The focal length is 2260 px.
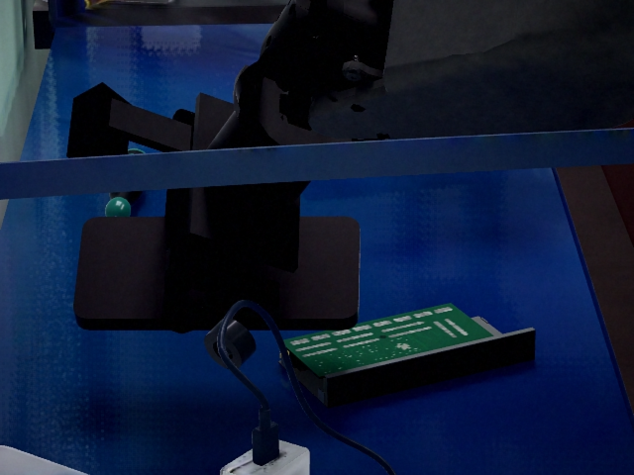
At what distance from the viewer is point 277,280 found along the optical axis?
4.332ft

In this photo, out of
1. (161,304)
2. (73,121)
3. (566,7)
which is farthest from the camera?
(161,304)

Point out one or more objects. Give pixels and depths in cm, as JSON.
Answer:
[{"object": "electronic component", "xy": [377, 350], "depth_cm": 135.9}, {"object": "black cable", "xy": [231, 338], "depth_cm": 109.7}]

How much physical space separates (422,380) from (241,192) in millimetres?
191

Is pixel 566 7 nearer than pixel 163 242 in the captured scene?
Yes

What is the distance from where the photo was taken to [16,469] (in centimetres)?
119.7

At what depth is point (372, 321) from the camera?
1.398 metres

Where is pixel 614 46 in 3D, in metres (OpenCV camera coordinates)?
(0.140, -0.090, 1.065)

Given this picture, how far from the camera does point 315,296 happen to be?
4.305ft

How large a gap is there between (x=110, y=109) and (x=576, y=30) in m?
0.284

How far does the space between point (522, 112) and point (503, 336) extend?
27.4 cm

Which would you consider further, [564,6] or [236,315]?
[236,315]

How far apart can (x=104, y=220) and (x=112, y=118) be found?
0.145 m

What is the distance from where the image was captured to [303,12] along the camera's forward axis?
115.3cm

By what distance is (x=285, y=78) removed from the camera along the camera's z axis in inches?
45.95

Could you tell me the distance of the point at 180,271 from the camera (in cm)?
123.2

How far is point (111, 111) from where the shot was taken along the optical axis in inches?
48.14

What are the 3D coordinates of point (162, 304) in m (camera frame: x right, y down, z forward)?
(-0.087, 0.038, 1.283)
